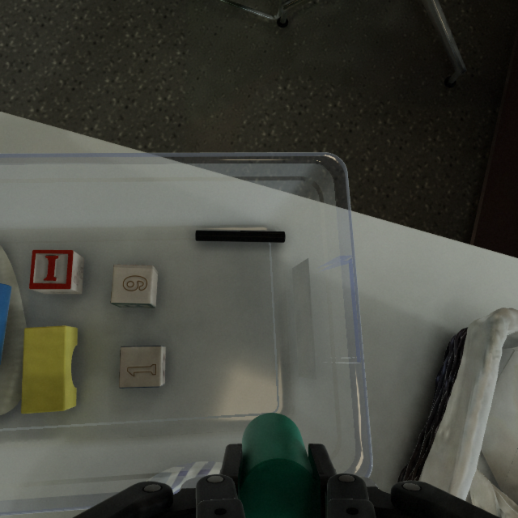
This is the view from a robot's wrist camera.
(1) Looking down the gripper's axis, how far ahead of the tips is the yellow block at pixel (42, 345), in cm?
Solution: 14 cm
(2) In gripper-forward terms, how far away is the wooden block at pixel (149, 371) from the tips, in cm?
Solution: 15 cm
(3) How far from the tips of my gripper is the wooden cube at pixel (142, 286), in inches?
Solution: 8 in
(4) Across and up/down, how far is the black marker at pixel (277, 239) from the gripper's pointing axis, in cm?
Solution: Right: 1 cm; up: 12 cm
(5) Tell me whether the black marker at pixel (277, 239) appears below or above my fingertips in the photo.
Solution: Above
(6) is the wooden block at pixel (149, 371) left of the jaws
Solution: Yes
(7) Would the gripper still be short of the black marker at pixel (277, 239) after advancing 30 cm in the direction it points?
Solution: No
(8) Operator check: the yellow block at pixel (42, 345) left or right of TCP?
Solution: Left
